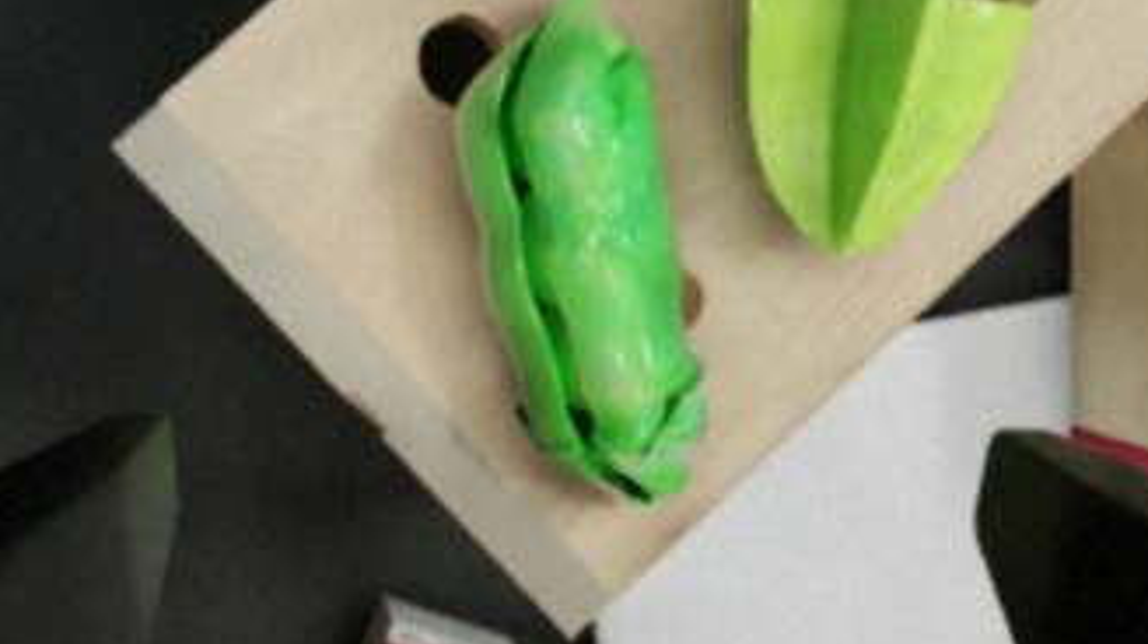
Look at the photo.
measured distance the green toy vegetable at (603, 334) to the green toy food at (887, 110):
5.8 centimetres.
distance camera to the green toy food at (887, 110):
19.8 centimetres.
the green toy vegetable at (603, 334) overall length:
8.5 centimetres.
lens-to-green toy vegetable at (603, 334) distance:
20.4 centimetres.
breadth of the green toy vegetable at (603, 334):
2.5 centimetres.
